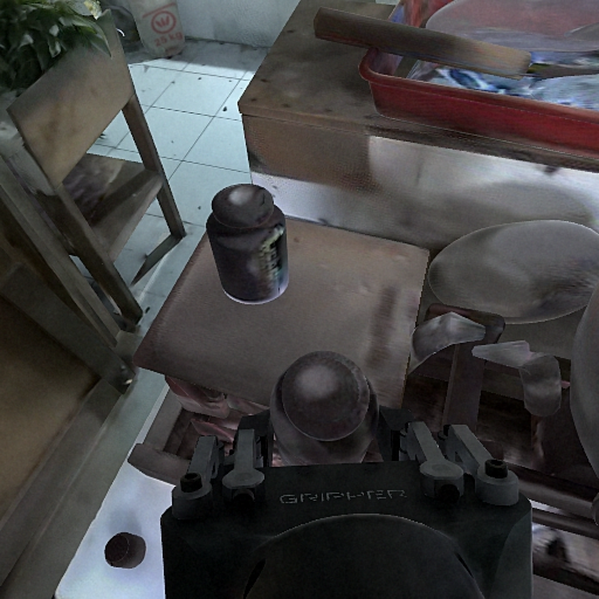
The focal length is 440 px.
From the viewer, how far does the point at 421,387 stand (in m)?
0.476

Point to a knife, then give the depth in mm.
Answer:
[452, 50], 453 mm

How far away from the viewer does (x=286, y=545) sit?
0.275 feet

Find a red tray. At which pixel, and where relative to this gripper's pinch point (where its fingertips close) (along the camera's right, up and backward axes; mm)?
[563, 118], offset (228, 220, -173)

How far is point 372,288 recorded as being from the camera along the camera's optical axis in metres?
0.339

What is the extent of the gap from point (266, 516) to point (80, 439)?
138.7 centimetres

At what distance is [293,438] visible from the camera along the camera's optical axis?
187 mm

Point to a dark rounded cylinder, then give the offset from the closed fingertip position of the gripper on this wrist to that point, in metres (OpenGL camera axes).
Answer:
[337,399], offset (0.004, 0.016, 0.051)

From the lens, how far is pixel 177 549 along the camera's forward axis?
104 millimetres

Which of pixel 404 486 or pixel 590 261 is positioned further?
pixel 590 261

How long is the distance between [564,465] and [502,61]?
0.390 metres

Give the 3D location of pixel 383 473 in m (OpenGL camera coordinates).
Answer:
(0.024, -0.050, -0.129)

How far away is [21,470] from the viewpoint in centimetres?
114.9

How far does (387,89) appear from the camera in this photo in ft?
1.438

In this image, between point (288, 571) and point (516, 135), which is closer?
point (288, 571)

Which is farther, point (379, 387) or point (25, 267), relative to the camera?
point (25, 267)

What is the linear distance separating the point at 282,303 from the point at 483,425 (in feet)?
0.868

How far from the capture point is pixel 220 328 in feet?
1.060

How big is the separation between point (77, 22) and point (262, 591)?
1353 mm

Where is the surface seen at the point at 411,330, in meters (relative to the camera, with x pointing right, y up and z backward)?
(0.080, -0.022, -0.319)
